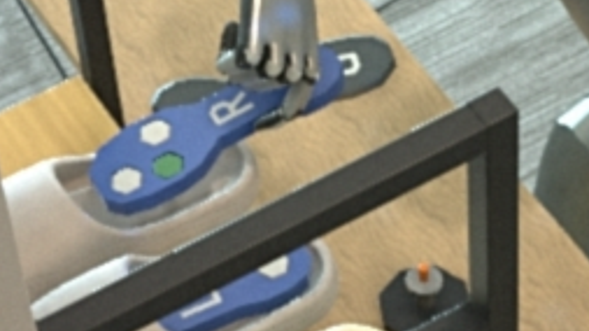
Euclidean distance the spot at pixel (341, 241) to the insole at (229, 127): 0.18 m.
distance from camera to the spot at pixel (420, 96): 2.27 m.
est. distance the spot at pixel (110, 61) to the spot at pixel (420, 96): 0.27 m.
the insole at (229, 127) distance from viewpoint: 2.05 m.
est. distance the spot at pixel (296, 87) to the spot at pixel (115, 201): 0.16 m.
distance camera to the spot at pixel (110, 61): 2.17 m.
